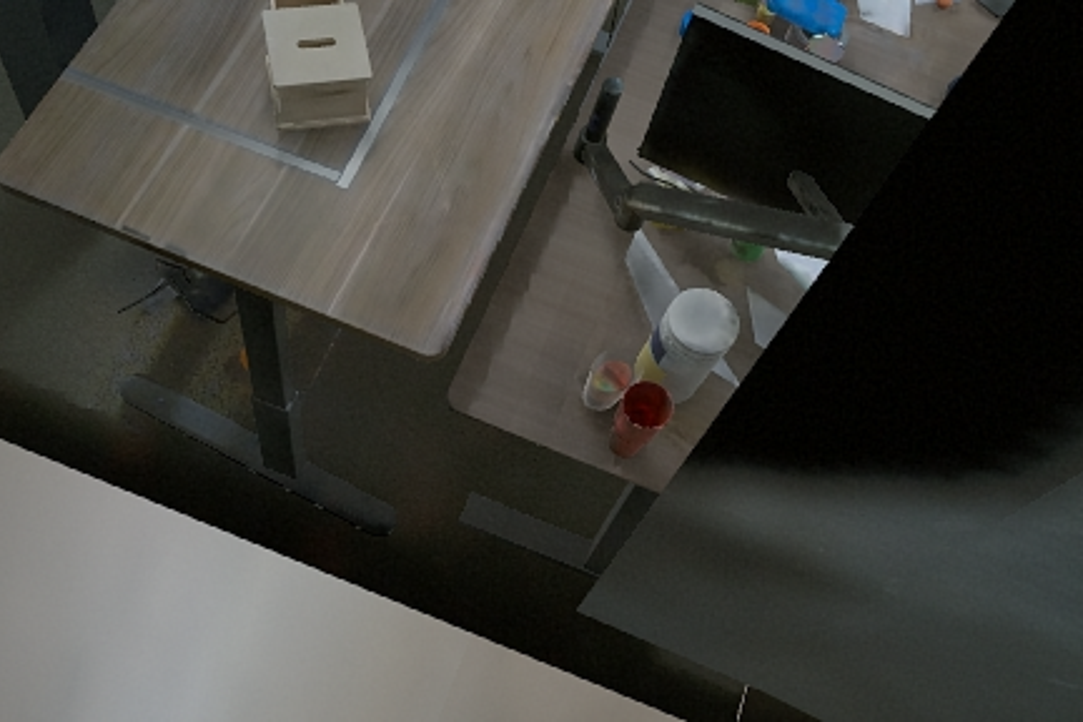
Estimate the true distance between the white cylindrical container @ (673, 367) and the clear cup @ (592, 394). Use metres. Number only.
0.13
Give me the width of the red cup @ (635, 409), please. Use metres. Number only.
0.07
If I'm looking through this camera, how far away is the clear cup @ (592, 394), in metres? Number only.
1.75
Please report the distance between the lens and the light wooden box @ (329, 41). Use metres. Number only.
1.78
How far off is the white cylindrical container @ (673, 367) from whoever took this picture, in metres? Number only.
1.70
